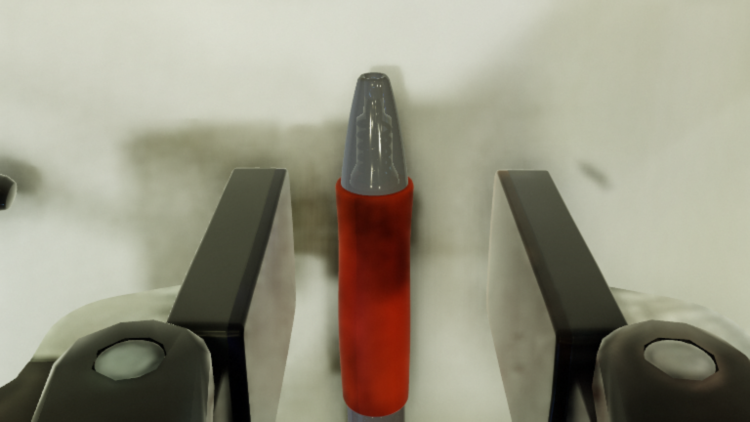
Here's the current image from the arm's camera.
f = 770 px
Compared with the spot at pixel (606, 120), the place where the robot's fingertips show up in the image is lower.
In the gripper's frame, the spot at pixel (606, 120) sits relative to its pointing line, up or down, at 11mm up.
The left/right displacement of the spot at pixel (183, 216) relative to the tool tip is 32mm left.
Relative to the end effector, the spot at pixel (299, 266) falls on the left.
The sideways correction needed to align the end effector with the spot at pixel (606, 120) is 33mm right.
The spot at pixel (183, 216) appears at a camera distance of 120mm.
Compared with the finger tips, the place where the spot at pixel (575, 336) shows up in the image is lower.
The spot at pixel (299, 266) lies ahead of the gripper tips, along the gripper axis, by 16mm.
